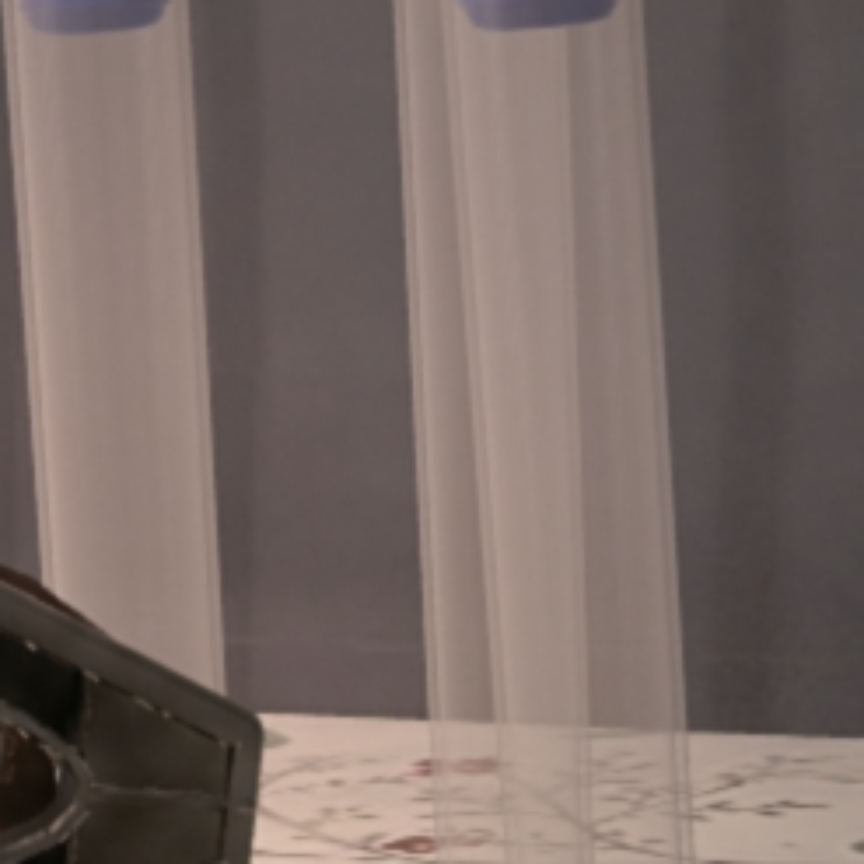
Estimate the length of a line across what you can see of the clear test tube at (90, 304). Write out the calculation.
Real size ≈ 1.4 cm
Opposite edges: (24, 308), (202, 298)
Size in pixels = √((202 - 24)² + (308 - 298)²) = 178 px
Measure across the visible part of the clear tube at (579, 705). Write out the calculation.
Real size ≈ 1.4 cm
Opposite edges: (493, 712), (685, 698)
Size in pixels = √((685 - 493)² + (712 - 698)²) = 193 px
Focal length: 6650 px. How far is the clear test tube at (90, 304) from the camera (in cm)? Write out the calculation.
Distance from the camera = focal length · real size / size in pixels = 6650 · 1.4 / 178 = 52.3 cm
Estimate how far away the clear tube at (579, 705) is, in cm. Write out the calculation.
Distance from the camera = focal length · real size / size in pixels = 6650 · 1.4 / 193 = 48.2 cm
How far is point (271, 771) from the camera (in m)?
1.112
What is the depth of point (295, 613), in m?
1.222
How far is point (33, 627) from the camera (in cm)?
52.8
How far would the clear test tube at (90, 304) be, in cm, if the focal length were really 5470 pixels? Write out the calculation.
Distance from the camera = focal length · real size / size in pixels = 5470 · 1.4 / 178 = 43.0 cm
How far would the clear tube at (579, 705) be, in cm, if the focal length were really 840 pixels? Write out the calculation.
Distance from the camera = focal length · real size / size in pixels = 840 · 1.4 / 193 = 6.1 cm
